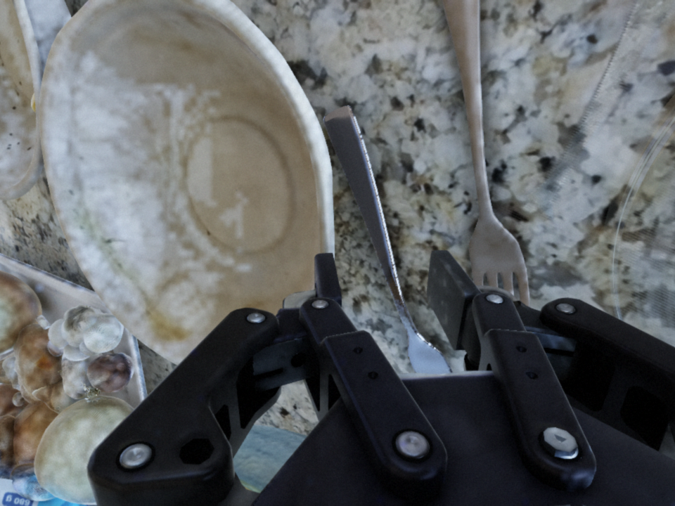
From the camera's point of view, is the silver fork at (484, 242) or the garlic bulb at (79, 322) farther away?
the garlic bulb
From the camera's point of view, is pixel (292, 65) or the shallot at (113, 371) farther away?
the shallot at (113, 371)
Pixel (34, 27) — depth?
23.6 cm
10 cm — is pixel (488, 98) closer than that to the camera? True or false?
false
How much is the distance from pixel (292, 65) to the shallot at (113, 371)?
30.6 cm
